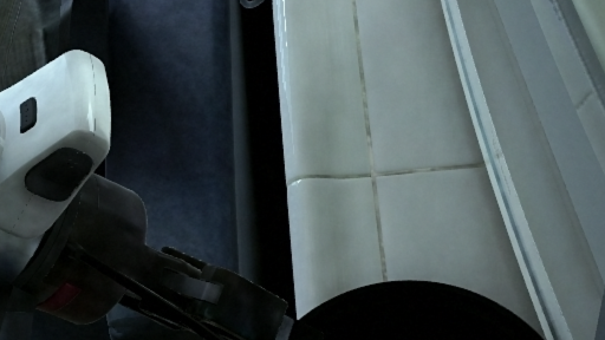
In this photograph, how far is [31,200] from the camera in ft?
2.225

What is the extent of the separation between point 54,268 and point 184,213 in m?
0.583

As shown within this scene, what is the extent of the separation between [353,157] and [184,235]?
360 millimetres

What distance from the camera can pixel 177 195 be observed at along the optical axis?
1299 millimetres

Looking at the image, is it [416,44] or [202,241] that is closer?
[416,44]

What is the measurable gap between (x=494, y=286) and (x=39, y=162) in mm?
337

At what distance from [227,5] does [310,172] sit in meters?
0.496

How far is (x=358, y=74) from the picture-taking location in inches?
38.75

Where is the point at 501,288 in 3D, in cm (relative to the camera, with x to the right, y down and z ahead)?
(12.0, 7.2, 89.7)

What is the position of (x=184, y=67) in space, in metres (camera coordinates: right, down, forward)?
(-0.108, -0.094, 1.363)

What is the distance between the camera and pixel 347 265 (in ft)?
2.987

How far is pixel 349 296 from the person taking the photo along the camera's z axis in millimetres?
835

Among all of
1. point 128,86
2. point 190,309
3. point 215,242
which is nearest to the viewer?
point 190,309

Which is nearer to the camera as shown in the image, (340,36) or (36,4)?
(340,36)

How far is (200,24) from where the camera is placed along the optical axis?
4.546 ft

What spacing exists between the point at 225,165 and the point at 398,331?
0.484 m

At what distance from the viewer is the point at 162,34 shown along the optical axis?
1.383 meters

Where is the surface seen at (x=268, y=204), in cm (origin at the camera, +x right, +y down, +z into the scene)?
(-4.5, 4.6, 196.4)

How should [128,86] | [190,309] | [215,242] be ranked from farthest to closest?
[128,86] > [215,242] > [190,309]

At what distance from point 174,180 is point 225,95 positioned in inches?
3.88

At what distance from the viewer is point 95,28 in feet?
5.412

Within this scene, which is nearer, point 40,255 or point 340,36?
point 40,255

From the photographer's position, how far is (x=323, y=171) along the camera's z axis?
0.943 meters
